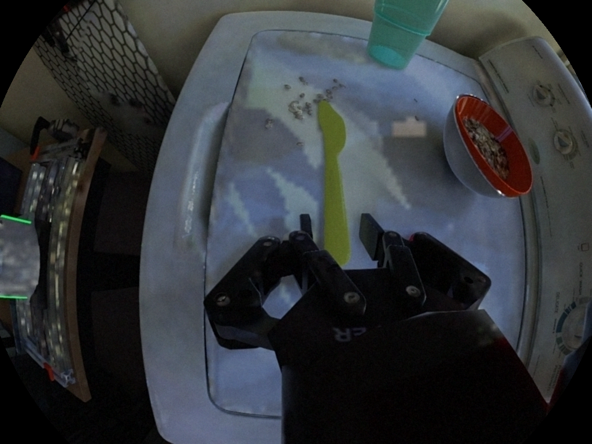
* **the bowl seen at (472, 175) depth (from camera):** 0.150 m.
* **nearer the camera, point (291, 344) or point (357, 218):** Point (291, 344).
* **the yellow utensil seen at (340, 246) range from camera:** 0.176 m.
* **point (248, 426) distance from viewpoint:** 0.153 m.
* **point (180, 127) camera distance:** 0.211 m.
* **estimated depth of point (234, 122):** 0.211 m.
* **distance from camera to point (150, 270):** 0.180 m.
